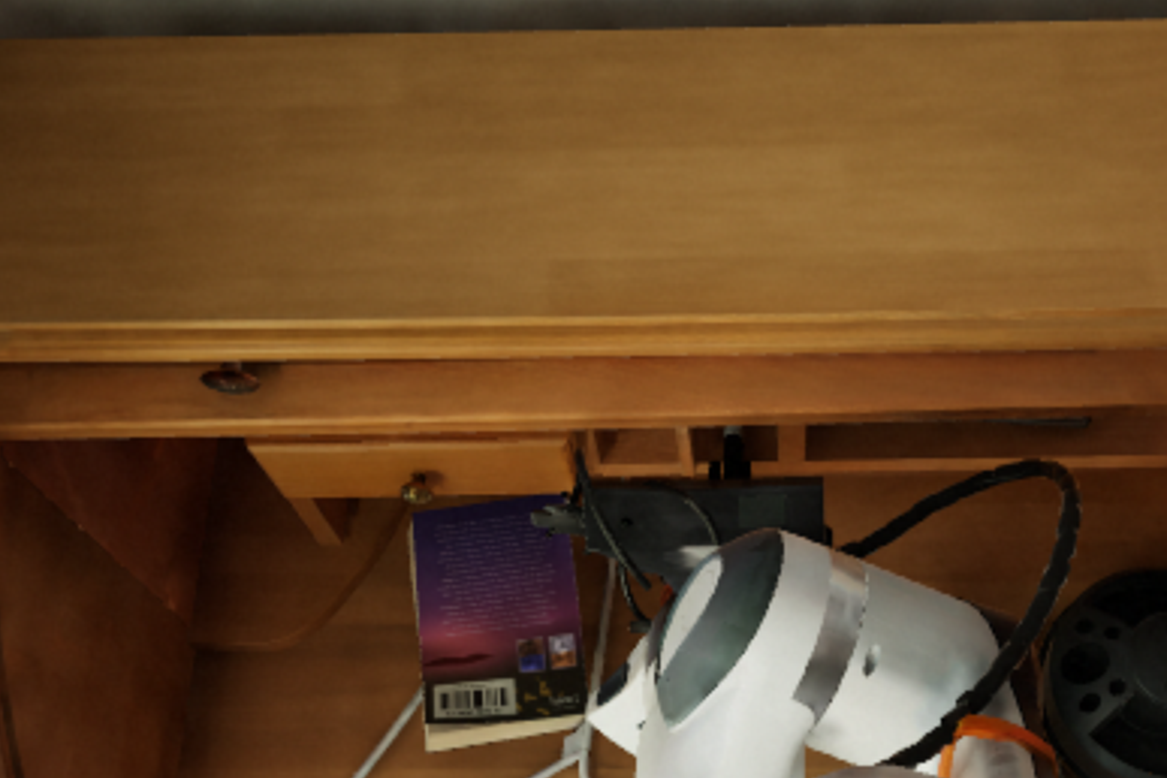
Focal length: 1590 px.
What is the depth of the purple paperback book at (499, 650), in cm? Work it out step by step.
Real size ≈ 16.4 cm
Edge pixels: (485, 504), (508, 738)
Apparent size = sqrt((508 - 485)^2 + (738 - 504)^2) = 235 px
Depth = focal length * real size / apparent size = 1590 * 16.4 / 235 = 111.0 cm
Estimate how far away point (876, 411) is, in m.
0.866
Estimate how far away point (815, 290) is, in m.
0.833
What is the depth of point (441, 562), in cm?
109.5
